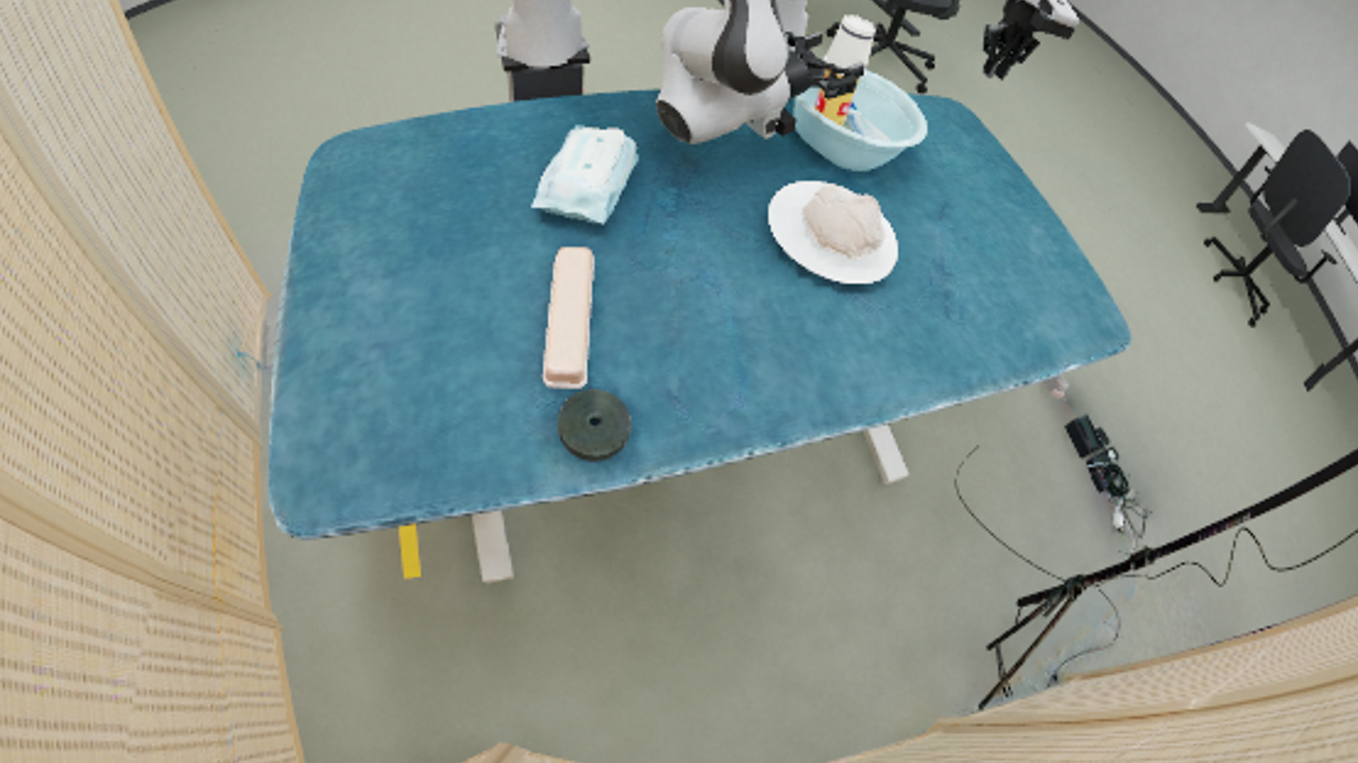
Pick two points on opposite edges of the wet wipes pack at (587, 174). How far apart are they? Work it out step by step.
True size ≈ 10.4 cm
Edge pixels: (555, 158), (621, 191)
Size in the image = √((621 - 555)² + (191 - 158)²) = 74 px
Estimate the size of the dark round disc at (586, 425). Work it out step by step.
True size ≈ 7.9 cm
Edge pixels: (557, 425), (630, 425)
Size in the image = 630 - 557 = 73 px
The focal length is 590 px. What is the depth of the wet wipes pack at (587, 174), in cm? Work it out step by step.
Depth = focal length × true size / size in the image = 590 × 10.4 / 74 = 82.9 cm
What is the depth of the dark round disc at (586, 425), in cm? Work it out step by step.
Depth = focal length × true size / size in the image = 590 × 7.9 / 73 = 63.8 cm
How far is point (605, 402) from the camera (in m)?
0.65
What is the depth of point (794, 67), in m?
0.72
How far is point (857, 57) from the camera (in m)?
0.77
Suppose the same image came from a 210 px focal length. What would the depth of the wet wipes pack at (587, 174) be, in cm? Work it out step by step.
Depth = focal length × true size / size in the image = 210 × 10.4 / 74 = 29.5 cm
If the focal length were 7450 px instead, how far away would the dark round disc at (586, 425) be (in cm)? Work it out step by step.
Depth = focal length × true size / size in the image = 7450 × 7.9 / 73 = 806.2 cm
